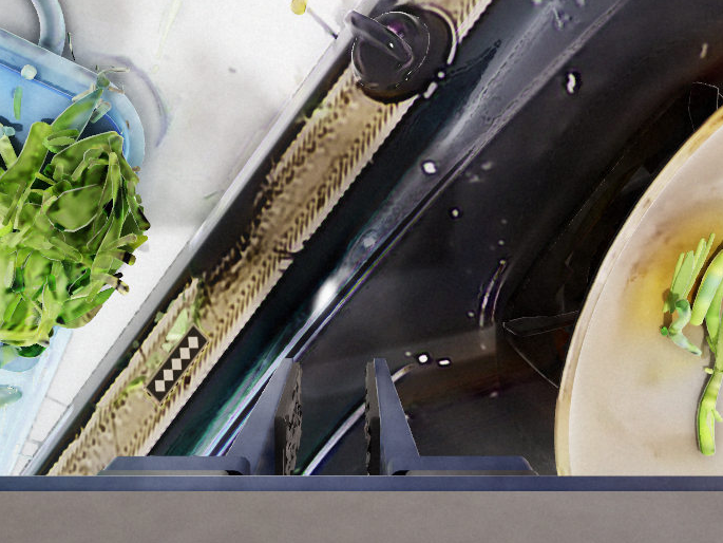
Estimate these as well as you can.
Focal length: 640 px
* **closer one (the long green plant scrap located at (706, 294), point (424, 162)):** point (424, 162)
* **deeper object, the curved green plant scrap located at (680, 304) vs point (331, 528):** the curved green plant scrap located at (680, 304)
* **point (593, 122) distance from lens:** 34.4 cm
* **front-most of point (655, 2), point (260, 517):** point (260, 517)
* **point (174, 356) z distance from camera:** 35.9 cm
